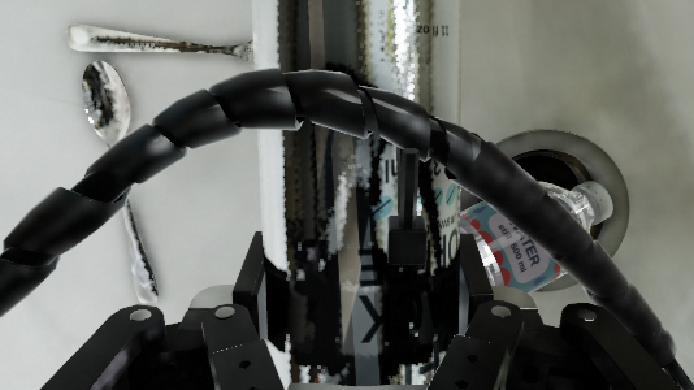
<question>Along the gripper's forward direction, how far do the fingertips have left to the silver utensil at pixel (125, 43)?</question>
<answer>Roughly 213 mm.</answer>
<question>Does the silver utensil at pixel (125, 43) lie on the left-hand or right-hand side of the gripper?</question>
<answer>Left!</answer>
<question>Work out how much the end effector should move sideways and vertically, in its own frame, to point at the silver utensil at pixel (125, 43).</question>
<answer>Left: 154 mm and up: 36 mm.</answer>
